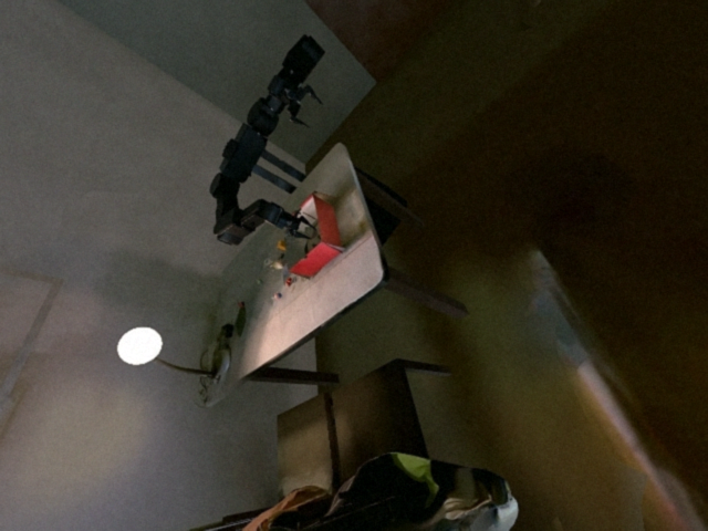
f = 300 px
### Need depth of the beige desk lamp at pixel (136, 351) from the camera. Answer in a sentence.
It's about 1.19m away.

### Between the open cardboard box at pixel (329, 249) and the point at (309, 55), which is at greater depth? Tell me briefly.
The point at (309, 55).

### Let me know the depth of the point at (263, 139). Tell me briefly.
1.46m from the camera.

### Quick one: depth of the point at (279, 246)? Tell me briefly.
Around 1.32m.

### Estimate the camera's range to the point at (271, 208). Tell me briefly.
Depth: 1.10m.

### The point at (247, 163) is it farther from camera than the point at (299, 235)? Write 1 for yes and 0 for no.
1

